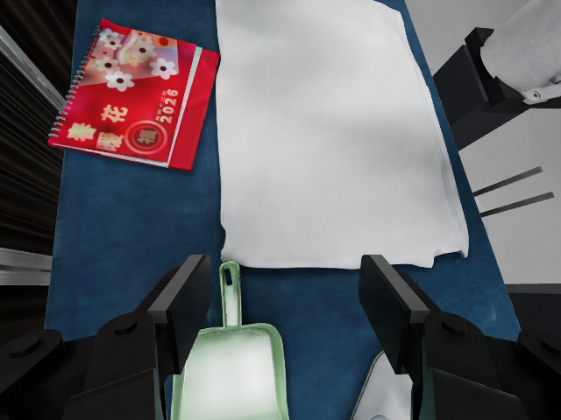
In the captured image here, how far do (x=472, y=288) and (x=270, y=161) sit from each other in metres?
0.350

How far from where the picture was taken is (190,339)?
0.273 ft

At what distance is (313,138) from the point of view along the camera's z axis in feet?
1.294

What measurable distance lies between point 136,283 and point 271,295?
0.527 ft

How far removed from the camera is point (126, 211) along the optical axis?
323 millimetres

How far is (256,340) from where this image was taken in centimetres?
30.5

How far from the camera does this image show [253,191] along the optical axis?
34.6 centimetres

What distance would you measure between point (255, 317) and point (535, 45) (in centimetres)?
62.5

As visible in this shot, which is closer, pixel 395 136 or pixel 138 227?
pixel 138 227

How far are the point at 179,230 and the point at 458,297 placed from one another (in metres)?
0.400

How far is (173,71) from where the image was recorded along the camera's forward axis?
1.246 feet

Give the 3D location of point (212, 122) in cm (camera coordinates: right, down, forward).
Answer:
(-10.0, -13.0, 38.0)

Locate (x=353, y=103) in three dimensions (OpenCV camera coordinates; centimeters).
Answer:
(12.2, -17.7, 42.7)

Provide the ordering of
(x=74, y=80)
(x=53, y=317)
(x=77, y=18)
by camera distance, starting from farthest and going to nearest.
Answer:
(x=77, y=18)
(x=74, y=80)
(x=53, y=317)

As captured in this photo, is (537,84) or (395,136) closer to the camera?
(395,136)

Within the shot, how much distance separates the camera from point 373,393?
0.959ft

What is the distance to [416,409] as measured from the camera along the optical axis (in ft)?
0.204
